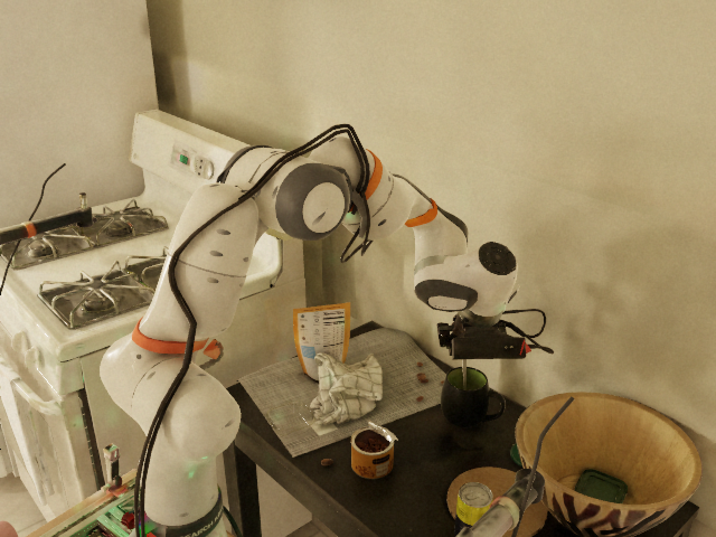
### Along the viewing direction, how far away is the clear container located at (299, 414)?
Approx. 1.5 metres

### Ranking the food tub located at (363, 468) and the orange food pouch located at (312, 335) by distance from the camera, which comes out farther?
The orange food pouch

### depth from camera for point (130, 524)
Approx. 1.0 metres

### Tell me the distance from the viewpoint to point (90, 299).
Approx. 1.6 metres

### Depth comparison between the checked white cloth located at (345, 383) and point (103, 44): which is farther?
Point (103, 44)

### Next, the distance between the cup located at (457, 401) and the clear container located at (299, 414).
Approx. 0.3 metres

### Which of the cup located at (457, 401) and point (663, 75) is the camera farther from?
The cup located at (457, 401)

